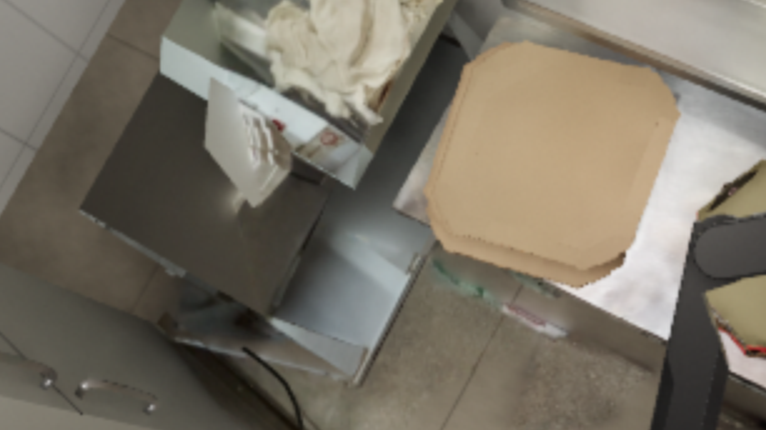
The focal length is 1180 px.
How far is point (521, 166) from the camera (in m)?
2.406
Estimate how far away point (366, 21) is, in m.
2.876
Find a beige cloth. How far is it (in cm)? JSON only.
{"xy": [354, 61], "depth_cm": 286.1}
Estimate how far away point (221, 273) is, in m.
2.983
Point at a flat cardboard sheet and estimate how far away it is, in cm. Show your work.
Position in the image: (516, 178)
Edge pixels: (520, 249), (591, 58)
Span in pixels = sqrt((591 - 520)^2 + (249 - 58)^2) = 204 px
Physical span: about 42.3 cm
Distance = focal length * physical span / span in pixels = 1180 * 42.3 / 204 = 244.7 cm
